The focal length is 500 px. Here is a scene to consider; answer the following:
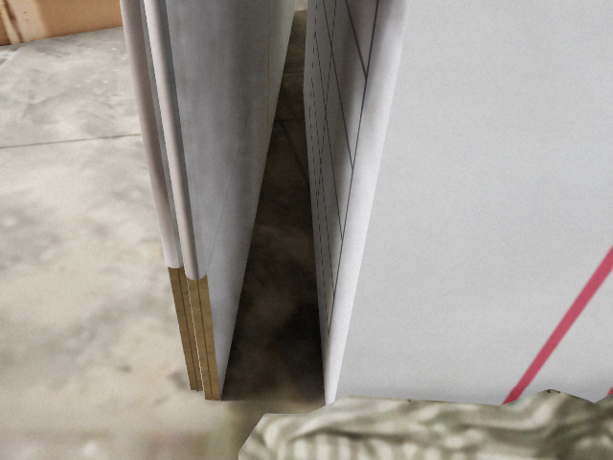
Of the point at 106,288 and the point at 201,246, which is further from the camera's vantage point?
the point at 106,288

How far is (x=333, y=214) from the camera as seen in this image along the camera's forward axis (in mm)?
288

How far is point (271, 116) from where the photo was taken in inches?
20.55

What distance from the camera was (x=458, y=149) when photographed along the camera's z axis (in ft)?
0.521

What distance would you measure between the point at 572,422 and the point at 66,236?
0.381 metres

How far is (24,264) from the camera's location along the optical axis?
1.284 ft

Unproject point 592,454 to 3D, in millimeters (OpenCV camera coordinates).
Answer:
(142, 111, 249)

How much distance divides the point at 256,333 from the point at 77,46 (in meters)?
0.511

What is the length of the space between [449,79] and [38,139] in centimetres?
48.5

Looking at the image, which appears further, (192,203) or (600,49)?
(192,203)

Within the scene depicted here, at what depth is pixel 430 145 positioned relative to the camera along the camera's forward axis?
15.8cm

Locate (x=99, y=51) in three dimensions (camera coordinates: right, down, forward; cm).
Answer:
(-27.0, -23.3, 65.4)

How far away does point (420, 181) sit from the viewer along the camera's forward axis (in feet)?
0.552

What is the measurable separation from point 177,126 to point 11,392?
245 millimetres

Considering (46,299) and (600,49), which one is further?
(46,299)

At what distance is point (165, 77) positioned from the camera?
0.523ft

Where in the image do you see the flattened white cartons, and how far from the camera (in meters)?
(206, 80), 0.195 meters

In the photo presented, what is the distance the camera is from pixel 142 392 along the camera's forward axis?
1.055 ft
